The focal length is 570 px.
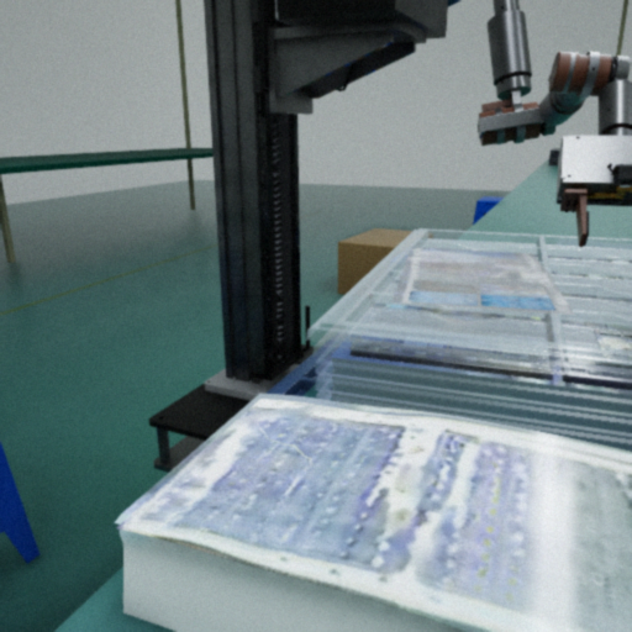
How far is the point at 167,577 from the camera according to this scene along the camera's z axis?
256mm

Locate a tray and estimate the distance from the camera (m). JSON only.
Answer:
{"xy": [594, 426], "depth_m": 0.371}

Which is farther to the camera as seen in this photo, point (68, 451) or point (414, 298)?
point (68, 451)

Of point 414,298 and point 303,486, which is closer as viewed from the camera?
point 303,486

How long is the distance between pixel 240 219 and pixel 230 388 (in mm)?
336

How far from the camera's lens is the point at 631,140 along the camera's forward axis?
744 mm

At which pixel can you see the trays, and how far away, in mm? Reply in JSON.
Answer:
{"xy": [482, 385], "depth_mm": 388}

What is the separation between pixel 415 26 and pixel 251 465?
2.680 ft

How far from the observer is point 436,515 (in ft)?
0.792

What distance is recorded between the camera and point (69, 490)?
4.898 feet

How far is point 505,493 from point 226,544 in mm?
125

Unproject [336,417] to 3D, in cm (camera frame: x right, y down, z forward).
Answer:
(1.2, 5.9, 33.1)

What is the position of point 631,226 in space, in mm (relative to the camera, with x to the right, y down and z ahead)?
(723, -205, 1309)

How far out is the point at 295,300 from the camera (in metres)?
1.179

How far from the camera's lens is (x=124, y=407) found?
193.5 centimetres

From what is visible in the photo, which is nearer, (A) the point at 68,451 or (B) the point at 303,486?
(B) the point at 303,486

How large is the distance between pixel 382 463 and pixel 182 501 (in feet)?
0.317

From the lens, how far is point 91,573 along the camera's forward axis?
3.984ft

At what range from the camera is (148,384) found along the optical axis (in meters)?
2.112
